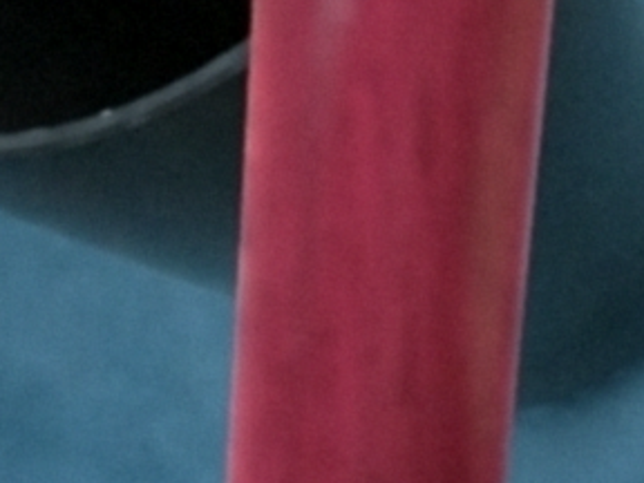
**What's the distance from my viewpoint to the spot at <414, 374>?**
3.1in

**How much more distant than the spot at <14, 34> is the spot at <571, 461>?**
1.9in

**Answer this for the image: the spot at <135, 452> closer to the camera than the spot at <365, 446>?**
no

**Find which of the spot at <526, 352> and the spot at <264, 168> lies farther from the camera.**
the spot at <526, 352>

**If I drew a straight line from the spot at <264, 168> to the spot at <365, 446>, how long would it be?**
0.6in

